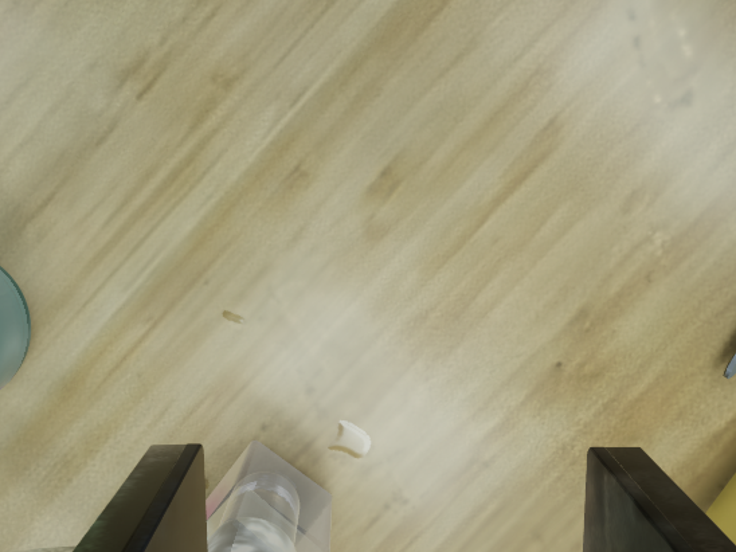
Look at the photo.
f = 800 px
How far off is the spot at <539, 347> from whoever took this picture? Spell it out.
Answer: Twenty-nine centimetres.
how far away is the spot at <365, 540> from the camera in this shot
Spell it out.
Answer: Thirty centimetres.
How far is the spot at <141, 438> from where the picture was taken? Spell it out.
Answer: Twenty-nine centimetres.
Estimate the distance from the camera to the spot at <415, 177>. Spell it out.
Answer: Twenty-nine centimetres.
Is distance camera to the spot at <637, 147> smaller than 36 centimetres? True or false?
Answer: True.
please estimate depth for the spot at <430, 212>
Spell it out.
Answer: Twenty-nine centimetres.
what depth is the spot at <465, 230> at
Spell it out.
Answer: Twenty-nine centimetres.
